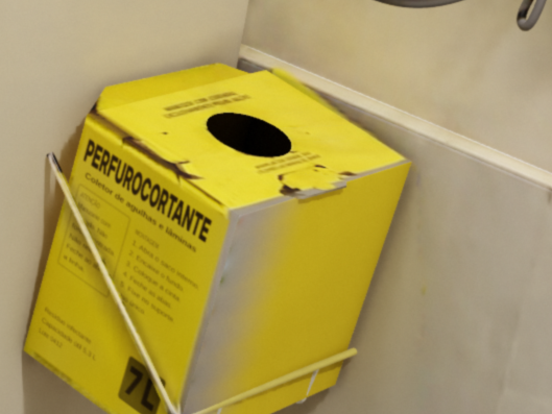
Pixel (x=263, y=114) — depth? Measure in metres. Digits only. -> 1.81
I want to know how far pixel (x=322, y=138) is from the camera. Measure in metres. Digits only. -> 1.80
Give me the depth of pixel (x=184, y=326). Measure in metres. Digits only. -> 1.70
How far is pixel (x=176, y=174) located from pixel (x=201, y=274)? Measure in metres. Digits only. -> 0.08
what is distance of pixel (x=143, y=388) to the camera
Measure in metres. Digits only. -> 1.74
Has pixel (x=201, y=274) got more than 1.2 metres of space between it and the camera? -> Yes
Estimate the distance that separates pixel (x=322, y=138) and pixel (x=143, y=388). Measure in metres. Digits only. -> 0.25
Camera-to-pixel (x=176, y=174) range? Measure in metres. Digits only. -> 1.67
